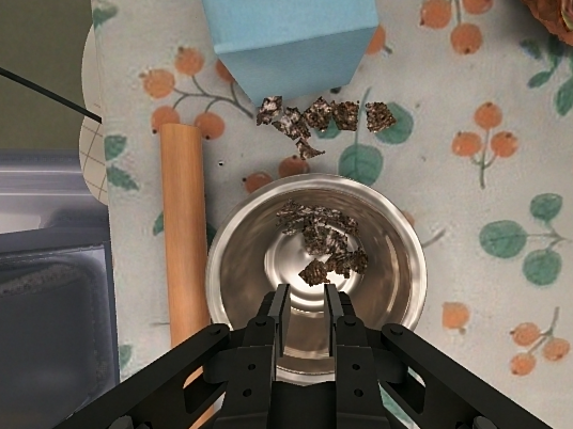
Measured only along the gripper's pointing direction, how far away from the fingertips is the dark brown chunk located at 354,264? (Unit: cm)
Ignoring sideways offset, the dark brown chunk located at 354,264 is ahead of the fingertips along the tool axis by 3.9 cm.
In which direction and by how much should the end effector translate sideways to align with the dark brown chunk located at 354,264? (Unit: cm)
The left/right displacement of the dark brown chunk located at 354,264 relative to the tool tip is 3.5 cm to the right.
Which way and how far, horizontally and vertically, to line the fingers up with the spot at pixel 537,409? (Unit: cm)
You point straight at the spot at pixel 537,409 after moving 19.4 cm to the right and 12.0 cm down.
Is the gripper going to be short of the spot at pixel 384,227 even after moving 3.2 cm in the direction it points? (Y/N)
N
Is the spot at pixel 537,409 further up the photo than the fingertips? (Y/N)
N.
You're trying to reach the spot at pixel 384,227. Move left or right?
In this image, the spot at pixel 384,227 sits on the gripper's right.
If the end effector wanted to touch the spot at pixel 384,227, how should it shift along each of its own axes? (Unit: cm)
Measured from the fingertips in the gripper's frame, the spot at pixel 384,227 lies 4.9 cm to the right, 4.2 cm up and 1.7 cm forward.
